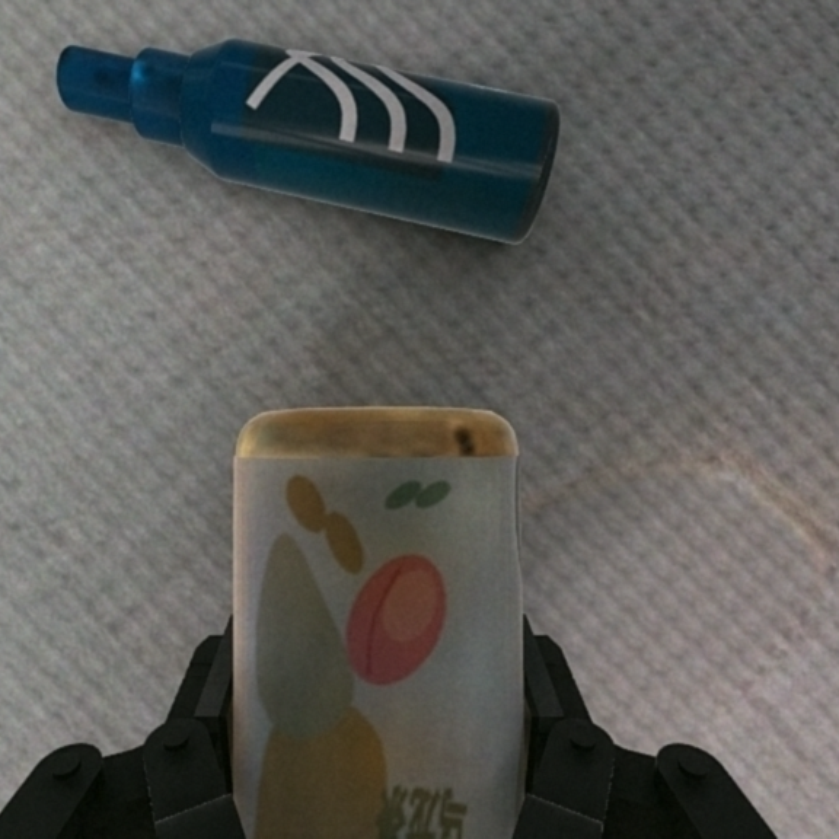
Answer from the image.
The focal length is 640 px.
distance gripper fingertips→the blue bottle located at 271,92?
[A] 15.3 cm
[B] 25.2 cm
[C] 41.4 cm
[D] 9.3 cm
A

